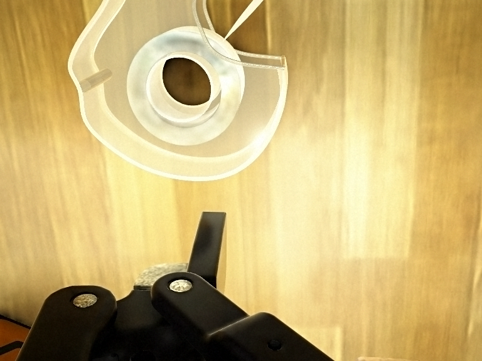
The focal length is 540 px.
Prompt: Determine the displacement, expressed in the gripper frame, that brings the fingertips to the clear tape dispenser at (159, 125). (Unit: centimeters) Roughly is fine.
Response: left: 7 centimeters; up: 3 centimeters; forward: 2 centimeters

Prompt: What planar move lines the claw up with point (25, 42), no forward motion? (Unit: centimeters) Roughly is fine.
Response: left: 12 centimeters; up: 5 centimeters

Prompt: Give the distance from the end effector fingertips to point (74, 170). (Unit: centimeters) Roughly is fine.
Response: about 12 centimeters

Prompt: Shift needed to aim at point (235, 262), excluding any forward motion? (Unit: centimeters) Roughly is fine.
Response: left: 4 centimeters; down: 4 centimeters

